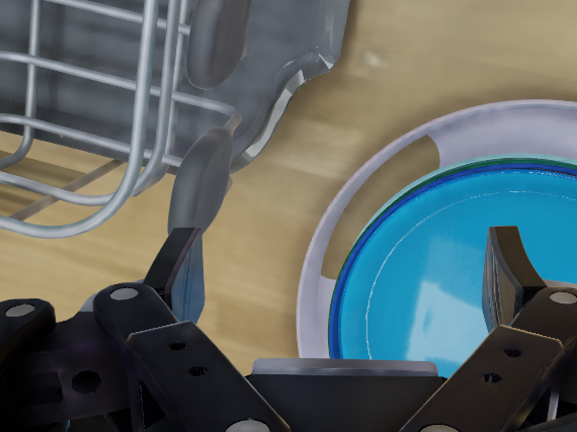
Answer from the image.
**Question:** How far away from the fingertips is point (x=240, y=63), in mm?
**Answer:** approximately 206 mm

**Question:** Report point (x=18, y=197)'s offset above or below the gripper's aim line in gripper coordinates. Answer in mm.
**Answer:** 39 mm down

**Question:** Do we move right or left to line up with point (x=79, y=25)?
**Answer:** left

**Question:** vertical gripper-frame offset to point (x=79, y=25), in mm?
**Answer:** 28 mm up

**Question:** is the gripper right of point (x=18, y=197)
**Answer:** yes

